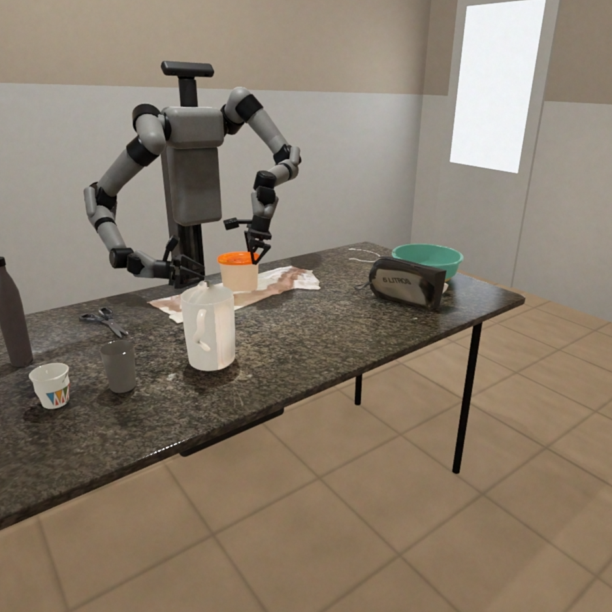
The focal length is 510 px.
How long is the white printed mug please?
Options: 10cm | 6cm | 16cm
Answer:
10cm
How long is the frosted plastic pitcher please?
Options: 23cm | 11cm
Answer:
23cm
How long is the bag please?
Options: 25cm | 14cm
Answer:
25cm
Jaw opening for the frosted plastic pitcher?
Options: 79cm | 12cm | 42cm | 22cm
Answer:
12cm
